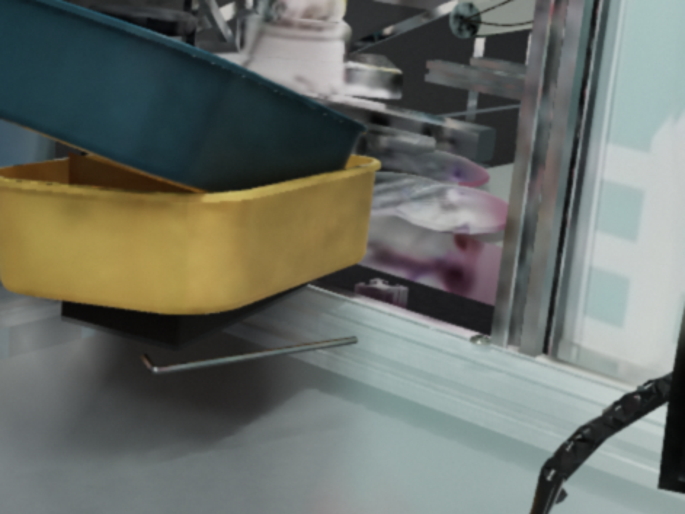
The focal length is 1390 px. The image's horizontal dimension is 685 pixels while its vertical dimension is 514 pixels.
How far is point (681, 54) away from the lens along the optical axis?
73.8 cm

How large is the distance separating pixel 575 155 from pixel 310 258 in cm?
15.9

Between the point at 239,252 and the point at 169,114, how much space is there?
0.090m

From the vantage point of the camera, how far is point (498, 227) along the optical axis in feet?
3.340

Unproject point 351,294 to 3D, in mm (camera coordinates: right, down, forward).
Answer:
(5, 24, 870)

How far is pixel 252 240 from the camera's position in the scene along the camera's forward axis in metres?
0.712

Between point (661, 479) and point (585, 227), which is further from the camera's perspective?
point (585, 227)

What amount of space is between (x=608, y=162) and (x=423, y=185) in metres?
0.329

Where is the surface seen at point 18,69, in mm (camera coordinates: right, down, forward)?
(-156, -90, 666)

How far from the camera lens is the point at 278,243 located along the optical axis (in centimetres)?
74.1

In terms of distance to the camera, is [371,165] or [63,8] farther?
[371,165]

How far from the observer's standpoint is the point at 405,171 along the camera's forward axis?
115.6 cm

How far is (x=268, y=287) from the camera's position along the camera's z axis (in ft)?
2.427

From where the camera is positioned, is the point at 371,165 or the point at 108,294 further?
the point at 371,165

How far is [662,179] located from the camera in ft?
2.476

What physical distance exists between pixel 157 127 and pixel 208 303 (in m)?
0.101

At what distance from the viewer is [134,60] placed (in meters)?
0.641
